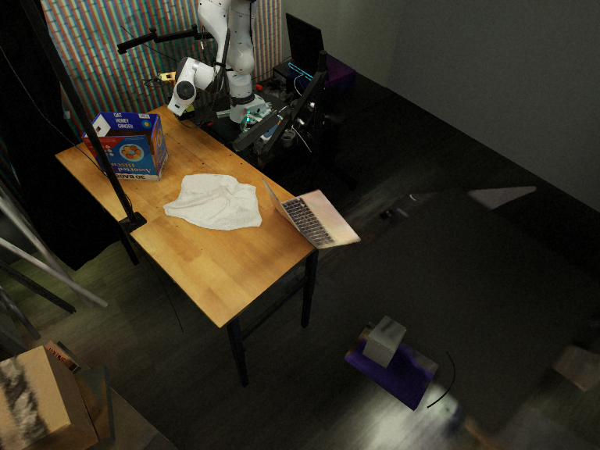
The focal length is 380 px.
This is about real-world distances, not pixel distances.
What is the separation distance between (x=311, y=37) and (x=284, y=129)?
3.379 feet

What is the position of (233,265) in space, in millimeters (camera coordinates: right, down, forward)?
(-244, 147, 1399)

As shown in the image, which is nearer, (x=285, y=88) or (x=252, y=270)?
(x=252, y=270)

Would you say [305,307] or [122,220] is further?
[305,307]

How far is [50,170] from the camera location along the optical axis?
1922 mm

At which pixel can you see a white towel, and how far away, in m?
[230, 195], 1.612 m

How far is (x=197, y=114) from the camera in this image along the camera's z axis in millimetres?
2127

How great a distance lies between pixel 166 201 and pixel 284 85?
116.6 cm

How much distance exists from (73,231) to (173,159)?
36.64 inches

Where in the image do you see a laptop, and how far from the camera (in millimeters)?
(315, 226), 1505 millimeters

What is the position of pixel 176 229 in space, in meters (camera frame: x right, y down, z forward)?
(-0.481, 0.017, 1.498)

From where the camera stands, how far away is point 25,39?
1.54 metres

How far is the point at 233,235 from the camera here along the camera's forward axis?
58.53 inches

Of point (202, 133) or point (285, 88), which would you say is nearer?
point (202, 133)

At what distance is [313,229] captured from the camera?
1.50m

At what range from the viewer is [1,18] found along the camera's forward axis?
144.5 cm

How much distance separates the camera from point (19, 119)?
1.69 meters

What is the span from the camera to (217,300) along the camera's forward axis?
130.6 centimetres

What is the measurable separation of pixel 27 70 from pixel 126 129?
45.0 cm
